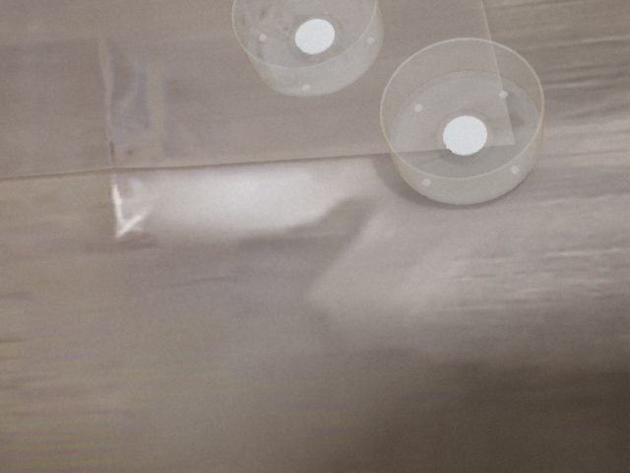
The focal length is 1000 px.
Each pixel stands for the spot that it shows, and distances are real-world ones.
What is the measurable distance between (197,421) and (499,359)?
0.069m

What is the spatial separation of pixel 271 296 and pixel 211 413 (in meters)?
0.030

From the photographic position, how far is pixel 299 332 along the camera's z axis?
0.230 metres

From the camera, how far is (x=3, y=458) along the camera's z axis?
9.19 inches

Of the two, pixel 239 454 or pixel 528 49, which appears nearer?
pixel 239 454

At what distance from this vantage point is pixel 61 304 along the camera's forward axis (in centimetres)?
24.6

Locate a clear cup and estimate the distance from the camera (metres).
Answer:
(466,133), 0.237 metres

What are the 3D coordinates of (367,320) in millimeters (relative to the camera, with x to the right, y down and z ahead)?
(12, 19, 228)

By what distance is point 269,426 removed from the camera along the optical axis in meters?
0.223

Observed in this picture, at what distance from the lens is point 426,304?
0.744 ft

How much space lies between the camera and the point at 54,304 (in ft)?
0.810

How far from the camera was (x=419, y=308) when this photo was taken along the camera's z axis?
22.7 centimetres

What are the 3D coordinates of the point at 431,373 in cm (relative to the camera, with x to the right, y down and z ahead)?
(2.6, 3.0, 22.0)

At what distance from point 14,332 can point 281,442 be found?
2.92 inches

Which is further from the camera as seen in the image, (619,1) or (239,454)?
(619,1)

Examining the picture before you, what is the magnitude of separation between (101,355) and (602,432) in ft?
0.378

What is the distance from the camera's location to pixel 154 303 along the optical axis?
0.241 metres
